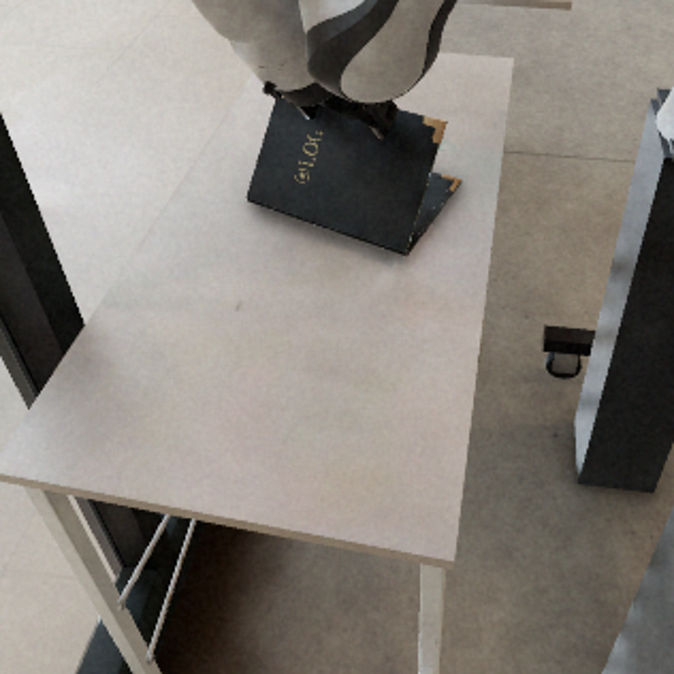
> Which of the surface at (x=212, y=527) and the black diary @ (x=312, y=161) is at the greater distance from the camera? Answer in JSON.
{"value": "surface at (x=212, y=527)"}
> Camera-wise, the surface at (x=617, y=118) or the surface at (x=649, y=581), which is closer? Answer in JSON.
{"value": "surface at (x=649, y=581)"}
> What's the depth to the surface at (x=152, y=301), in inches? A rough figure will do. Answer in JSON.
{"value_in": 32}
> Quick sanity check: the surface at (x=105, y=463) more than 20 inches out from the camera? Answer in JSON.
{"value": true}
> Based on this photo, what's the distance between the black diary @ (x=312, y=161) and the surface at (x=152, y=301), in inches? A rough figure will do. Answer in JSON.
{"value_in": 9}
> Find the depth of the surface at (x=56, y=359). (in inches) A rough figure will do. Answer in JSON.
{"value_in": 35}
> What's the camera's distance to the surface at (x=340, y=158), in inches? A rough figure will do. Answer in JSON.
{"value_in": 33}
